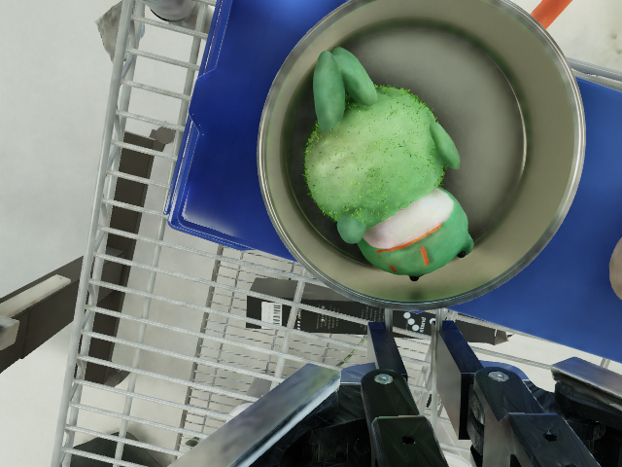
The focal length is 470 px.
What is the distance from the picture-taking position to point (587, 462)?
0.083 meters

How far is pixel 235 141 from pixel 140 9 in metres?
0.196

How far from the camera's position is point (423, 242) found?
14.4 cm

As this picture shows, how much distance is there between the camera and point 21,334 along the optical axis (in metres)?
0.659

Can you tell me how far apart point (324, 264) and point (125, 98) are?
0.235 metres

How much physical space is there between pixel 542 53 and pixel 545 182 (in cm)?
4.1

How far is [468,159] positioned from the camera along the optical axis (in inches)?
6.59

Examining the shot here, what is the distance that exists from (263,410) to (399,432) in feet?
0.097

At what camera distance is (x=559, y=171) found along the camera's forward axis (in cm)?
14.7

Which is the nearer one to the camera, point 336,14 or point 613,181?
point 336,14

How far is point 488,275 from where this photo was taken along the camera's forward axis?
15.2cm

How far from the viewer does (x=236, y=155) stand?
17.6cm

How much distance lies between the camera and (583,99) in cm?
16.9

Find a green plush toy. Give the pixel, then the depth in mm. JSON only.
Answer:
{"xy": [391, 164], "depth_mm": 137}

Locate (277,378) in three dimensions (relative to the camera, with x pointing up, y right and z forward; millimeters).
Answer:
(-107, -25, 345)

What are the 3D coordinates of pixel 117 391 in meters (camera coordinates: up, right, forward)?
(-0.118, -0.144, 0.350)

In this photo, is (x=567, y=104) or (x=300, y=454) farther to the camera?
(x=567, y=104)
